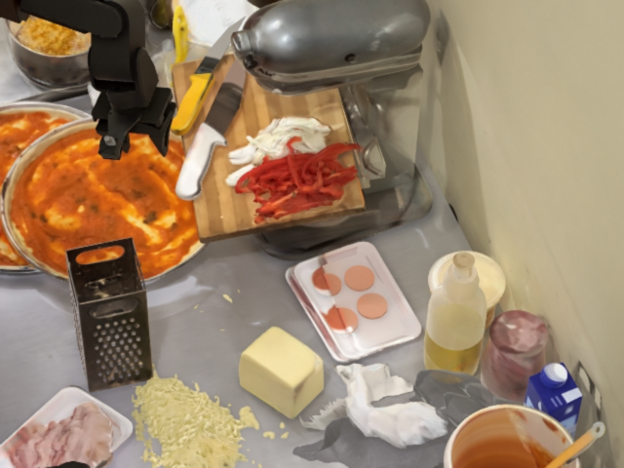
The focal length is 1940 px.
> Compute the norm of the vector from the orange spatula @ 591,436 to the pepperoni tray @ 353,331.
0.48 m.
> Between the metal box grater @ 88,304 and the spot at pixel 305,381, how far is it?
0.33 m.
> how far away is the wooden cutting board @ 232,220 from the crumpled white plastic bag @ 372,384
0.31 m.
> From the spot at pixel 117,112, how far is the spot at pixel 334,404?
0.51 m.
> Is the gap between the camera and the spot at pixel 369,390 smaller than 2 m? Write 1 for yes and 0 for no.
0
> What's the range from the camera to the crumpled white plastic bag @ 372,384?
2.80 m.
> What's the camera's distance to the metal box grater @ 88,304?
2.63 m.
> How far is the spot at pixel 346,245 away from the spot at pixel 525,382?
0.40 m.
